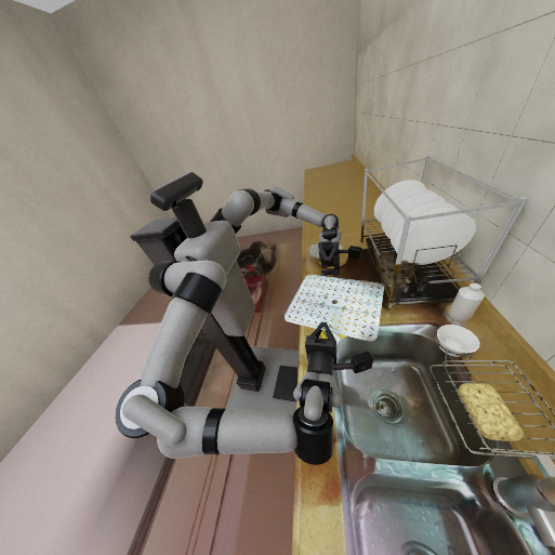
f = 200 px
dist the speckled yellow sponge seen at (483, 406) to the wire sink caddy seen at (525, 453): 7.4 centimetres
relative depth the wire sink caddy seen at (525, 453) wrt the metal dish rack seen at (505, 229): -21.5 centimetres
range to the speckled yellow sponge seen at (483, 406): 35.8 centimetres
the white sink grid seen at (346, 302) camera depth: 57.3 centimetres
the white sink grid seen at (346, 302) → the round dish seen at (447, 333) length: 23.6 centimetres
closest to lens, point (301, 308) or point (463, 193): point (301, 308)
